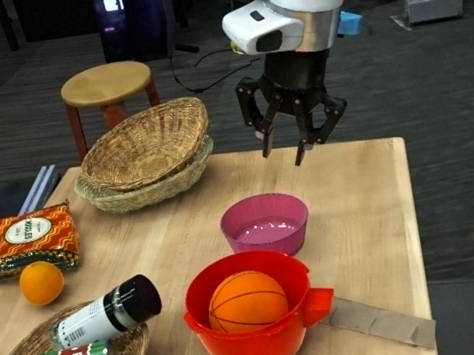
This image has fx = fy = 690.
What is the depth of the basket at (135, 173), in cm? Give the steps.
Physical size: about 21.1 cm
Edges: (81, 175), (208, 123)
Size in pixels = sqrt((208 - 81)^2 + (175 - 123)^2) = 137 px
Depth = focal length * physical size / size in pixels = 690 * 21.1 / 137 = 106.3 cm
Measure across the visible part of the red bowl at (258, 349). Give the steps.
Physical size: about 14.1 cm
Edges: (206, 267), (300, 346)
Size in pixels = sqrt((300 - 206)^2 + (346 - 267)^2) = 123 px
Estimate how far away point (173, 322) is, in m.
0.846
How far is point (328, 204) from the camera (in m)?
1.007
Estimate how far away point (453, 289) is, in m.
2.251
